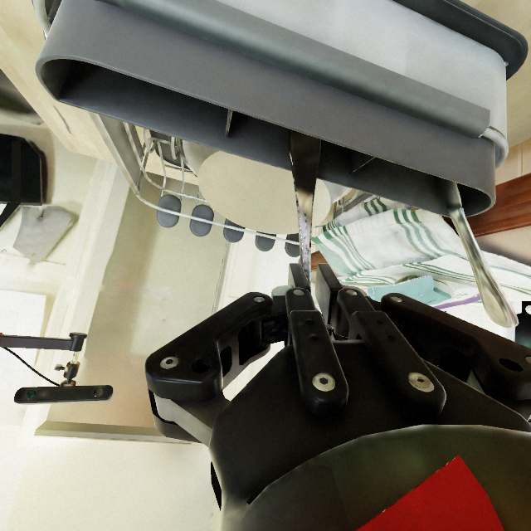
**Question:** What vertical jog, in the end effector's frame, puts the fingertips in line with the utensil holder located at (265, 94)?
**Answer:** 0.101 metres up

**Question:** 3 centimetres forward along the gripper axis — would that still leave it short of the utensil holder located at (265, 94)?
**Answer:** no

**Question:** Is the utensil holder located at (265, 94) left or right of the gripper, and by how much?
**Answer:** 0.026 metres left

